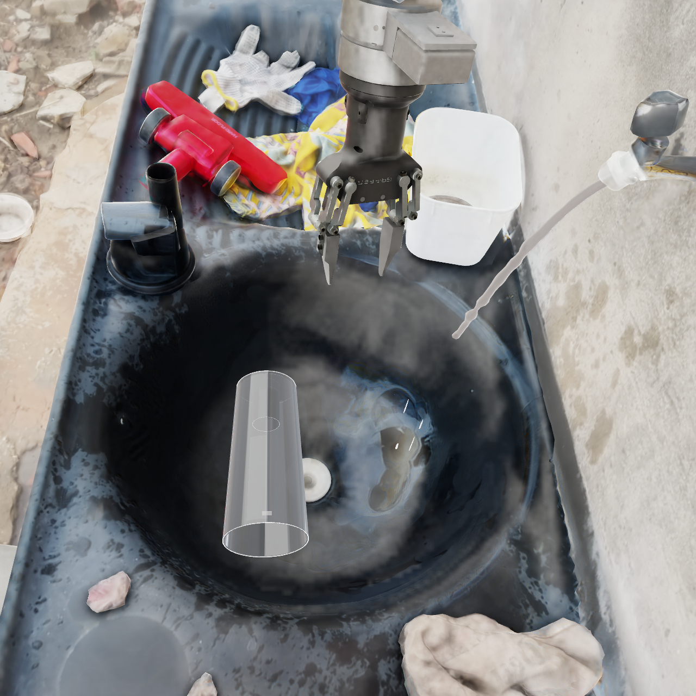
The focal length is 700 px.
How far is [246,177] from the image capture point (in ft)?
3.211

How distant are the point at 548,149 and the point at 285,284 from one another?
348mm

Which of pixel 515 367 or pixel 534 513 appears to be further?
pixel 515 367

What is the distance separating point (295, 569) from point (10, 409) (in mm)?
1135

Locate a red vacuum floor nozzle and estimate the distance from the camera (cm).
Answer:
(219,152), 93.4 cm

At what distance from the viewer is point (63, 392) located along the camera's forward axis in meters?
0.684

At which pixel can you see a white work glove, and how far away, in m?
[248, 69], 1.120 m

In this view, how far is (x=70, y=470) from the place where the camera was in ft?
2.149

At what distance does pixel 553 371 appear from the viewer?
74.4 centimetres

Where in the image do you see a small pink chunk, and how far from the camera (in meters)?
(109, 590), 0.587 meters

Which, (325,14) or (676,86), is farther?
(325,14)

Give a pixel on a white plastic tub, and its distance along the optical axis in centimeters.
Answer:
[454, 147], 90.8 centimeters

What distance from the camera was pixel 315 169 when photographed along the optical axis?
105.3 centimetres

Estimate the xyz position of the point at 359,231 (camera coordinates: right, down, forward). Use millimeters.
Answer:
(14, -149, 889)

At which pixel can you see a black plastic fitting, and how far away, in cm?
(147,268), 76.7 cm

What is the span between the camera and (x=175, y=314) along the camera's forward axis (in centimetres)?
81.4

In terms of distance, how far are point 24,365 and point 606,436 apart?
1.519 metres

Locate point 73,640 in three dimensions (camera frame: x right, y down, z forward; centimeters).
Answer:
(-22.4, 23.8, 56.7)

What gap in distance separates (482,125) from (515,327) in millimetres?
269

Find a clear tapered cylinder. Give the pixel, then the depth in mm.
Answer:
(271, 519), 730 mm

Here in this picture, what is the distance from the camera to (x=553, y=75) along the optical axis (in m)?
0.772

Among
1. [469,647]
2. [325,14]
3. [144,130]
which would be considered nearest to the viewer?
[469,647]

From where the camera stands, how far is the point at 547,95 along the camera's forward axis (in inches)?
31.05
